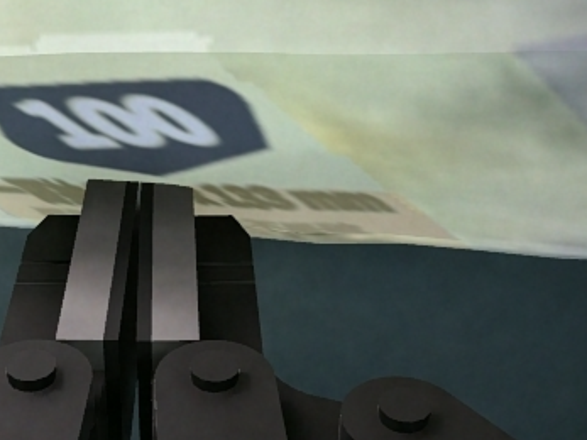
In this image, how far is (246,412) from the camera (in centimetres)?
11.8

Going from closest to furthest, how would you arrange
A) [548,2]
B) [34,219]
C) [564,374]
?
[548,2], [34,219], [564,374]

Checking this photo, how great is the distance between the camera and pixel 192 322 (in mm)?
132

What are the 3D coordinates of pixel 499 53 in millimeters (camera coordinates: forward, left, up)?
(111, -18, 15)

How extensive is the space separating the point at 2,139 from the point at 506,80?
0.208 ft

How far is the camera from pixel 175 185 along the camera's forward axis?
15.6 centimetres

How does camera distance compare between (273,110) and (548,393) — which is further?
(548,393)

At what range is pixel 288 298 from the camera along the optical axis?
0.241 meters

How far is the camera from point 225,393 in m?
0.121

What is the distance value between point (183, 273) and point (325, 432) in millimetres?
27

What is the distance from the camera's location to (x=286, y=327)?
0.789 feet

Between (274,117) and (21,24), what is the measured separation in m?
0.028

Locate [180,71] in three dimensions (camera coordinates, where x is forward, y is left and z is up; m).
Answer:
(0.124, 0.011, 0.015)

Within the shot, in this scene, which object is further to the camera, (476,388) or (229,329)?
(476,388)

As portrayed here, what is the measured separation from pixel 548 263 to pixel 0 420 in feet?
0.450

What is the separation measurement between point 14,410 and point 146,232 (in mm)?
35

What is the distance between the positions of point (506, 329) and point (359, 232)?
77mm

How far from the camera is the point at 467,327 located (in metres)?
0.233

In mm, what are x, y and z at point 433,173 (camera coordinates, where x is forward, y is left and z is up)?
(137, -15, 5)

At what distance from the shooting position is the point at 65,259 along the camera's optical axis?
14.8 centimetres

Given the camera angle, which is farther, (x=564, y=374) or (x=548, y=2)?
(x=564, y=374)

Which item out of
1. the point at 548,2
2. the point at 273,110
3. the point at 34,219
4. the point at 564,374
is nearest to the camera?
the point at 548,2

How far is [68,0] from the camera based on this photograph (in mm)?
122
